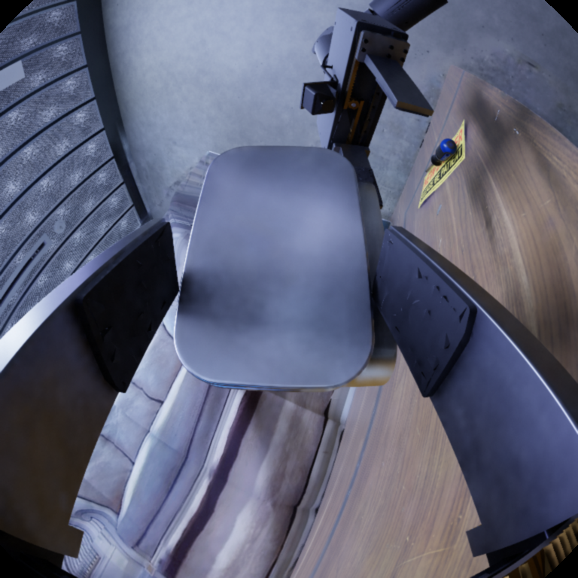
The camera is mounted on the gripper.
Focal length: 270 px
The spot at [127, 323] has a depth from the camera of 49 millimeters.
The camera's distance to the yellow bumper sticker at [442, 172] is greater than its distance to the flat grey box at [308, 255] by 371 millimeters.
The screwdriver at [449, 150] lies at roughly 381 millimeters from the camera.
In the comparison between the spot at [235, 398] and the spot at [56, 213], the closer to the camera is the spot at [235, 398].
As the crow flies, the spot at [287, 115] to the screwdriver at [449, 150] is 715 millimeters.
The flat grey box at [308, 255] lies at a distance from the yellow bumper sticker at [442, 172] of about 539 millimeters.
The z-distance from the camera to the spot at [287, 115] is 878 millimeters.
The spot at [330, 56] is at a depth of 198 millimeters.
